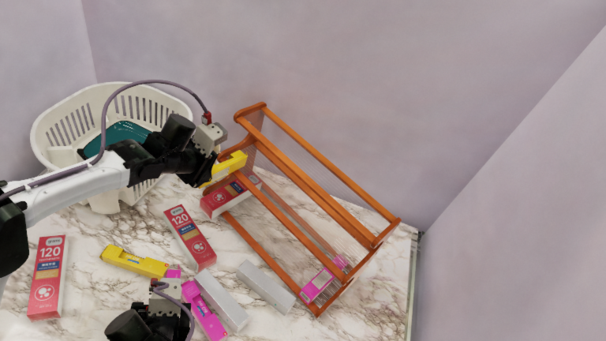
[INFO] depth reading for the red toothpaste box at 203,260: 98.0 centimetres
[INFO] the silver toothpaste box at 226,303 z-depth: 91.7 centimetres
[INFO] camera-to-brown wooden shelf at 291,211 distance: 100.9 centimetres
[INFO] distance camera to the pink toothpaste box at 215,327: 88.4 centimetres
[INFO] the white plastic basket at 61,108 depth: 106.5 centimetres
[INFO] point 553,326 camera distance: 60.6 centimetres
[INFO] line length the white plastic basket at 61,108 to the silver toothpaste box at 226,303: 71.8 centimetres
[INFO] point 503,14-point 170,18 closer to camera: point 503,14
